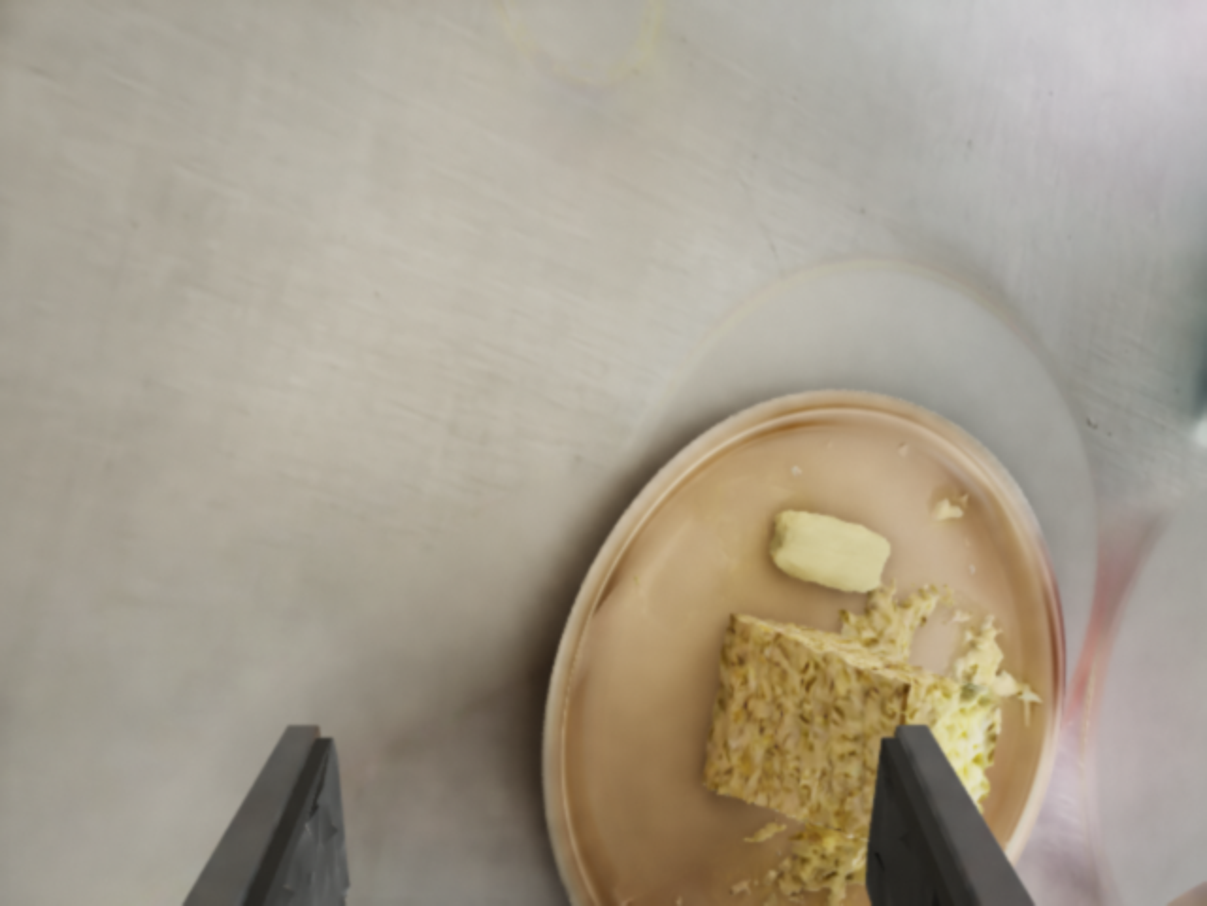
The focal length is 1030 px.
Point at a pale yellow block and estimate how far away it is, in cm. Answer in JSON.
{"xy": [851, 553], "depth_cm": 45.9}
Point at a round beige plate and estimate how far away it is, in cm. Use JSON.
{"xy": [651, 814], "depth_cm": 43.0}
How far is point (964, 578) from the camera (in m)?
0.508
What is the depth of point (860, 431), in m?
0.474
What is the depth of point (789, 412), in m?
0.440
